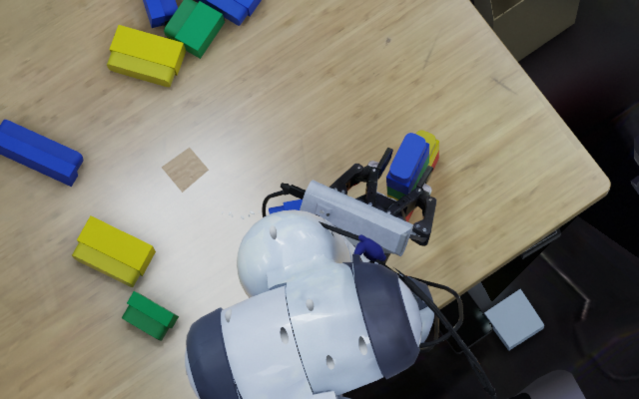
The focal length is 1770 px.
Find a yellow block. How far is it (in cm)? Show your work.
Position in the image: (163, 66)
Endpoints: (109, 46), (180, 66)
Size in the image = √((180 - 109)² + (66 - 46)²) = 74 px
Actual size ≈ 10.0 cm
Distance from the camera = focal length × actual size / size in the image = 1770 × 10.0 / 74 = 239.2 cm
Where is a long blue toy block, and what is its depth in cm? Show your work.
Position in the image: (50, 163)
Endpoints: (31, 168), (45, 136)
Size in the image = √((45 - 31)² + (168 - 136)²) = 35 px
Actual size ≈ 4.8 cm
Distance from the camera = focal length × actual size / size in the image = 1770 × 4.8 / 35 = 242.7 cm
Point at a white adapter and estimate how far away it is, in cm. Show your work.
Position in the image: (522, 318)
Endpoints: (501, 301), (526, 339)
Size in the image = √((526 - 501)² + (339 - 301)²) = 45 px
Actual size ≈ 7.9 cm
Distance from the camera = focal length × actual size / size in the image = 1770 × 7.9 / 45 = 310.7 cm
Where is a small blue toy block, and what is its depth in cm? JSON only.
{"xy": [410, 157], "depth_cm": 220.0}
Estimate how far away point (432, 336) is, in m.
3.102
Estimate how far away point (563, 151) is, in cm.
237.1
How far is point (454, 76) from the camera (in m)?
2.409
